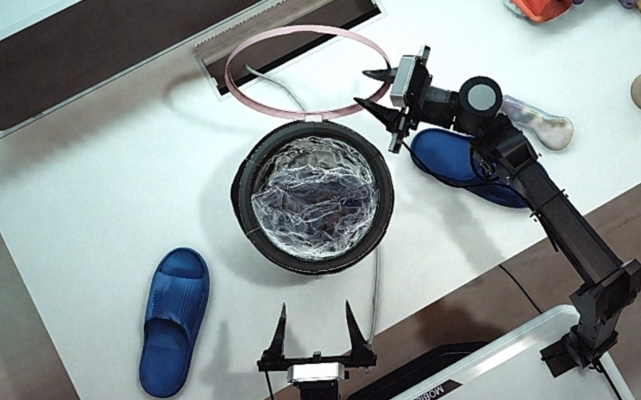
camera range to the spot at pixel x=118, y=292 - 5.1 feet
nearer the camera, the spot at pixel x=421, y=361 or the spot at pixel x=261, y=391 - the spot at pixel x=261, y=391
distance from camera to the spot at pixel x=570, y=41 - 5.3 feet
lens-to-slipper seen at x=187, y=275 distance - 5.1 feet
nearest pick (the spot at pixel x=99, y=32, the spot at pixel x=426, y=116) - the spot at pixel x=426, y=116
